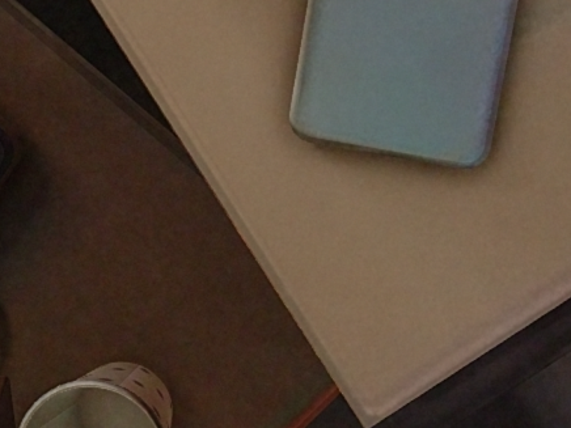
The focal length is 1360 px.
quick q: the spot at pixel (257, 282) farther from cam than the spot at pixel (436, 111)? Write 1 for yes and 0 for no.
1
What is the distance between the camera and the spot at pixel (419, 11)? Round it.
49 centimeters
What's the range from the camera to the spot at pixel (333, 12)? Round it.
49 centimeters
